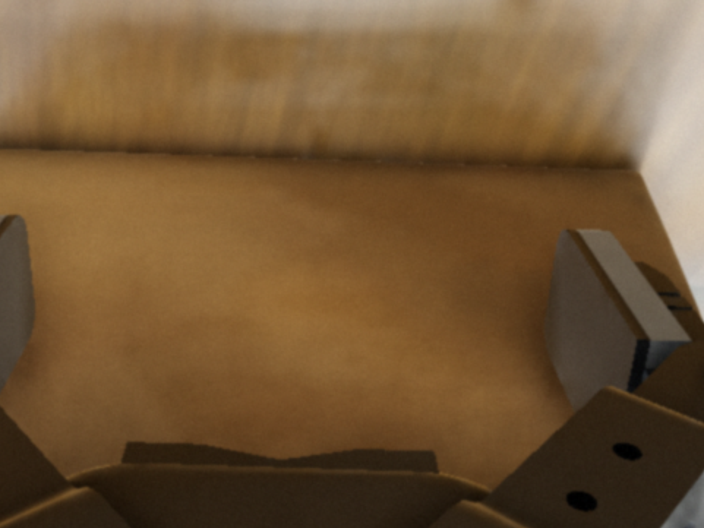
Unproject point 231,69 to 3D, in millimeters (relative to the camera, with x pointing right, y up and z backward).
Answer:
(-25, 41, -191)

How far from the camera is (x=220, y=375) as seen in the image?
15.8 cm

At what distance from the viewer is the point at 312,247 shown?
7.22 inches

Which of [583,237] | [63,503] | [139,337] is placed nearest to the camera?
[63,503]

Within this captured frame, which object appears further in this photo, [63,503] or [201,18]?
[201,18]

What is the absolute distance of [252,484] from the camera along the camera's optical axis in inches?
3.35

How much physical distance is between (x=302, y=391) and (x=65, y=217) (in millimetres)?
66

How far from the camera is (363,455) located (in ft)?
0.30

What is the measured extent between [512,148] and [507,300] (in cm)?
4.6

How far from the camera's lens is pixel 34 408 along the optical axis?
15.0cm

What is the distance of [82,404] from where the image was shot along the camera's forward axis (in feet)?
0.50

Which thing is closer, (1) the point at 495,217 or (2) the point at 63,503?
(2) the point at 63,503

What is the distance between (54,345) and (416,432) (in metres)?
0.07

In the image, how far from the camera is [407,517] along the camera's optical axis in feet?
0.27

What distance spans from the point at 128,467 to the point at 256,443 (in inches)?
2.48

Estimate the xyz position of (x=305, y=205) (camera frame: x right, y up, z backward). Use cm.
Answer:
(-1.0, 1.2, -19.3)

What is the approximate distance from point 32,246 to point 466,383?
88 millimetres

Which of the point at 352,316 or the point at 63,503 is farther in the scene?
the point at 352,316

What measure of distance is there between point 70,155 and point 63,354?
5.9 cm

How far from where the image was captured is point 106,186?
0.634 ft

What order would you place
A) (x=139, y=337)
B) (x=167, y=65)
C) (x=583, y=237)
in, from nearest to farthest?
(x=583, y=237), (x=139, y=337), (x=167, y=65)

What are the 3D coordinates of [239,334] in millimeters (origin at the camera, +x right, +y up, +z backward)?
(-20, -13, -165)

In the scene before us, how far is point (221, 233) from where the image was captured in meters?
0.18
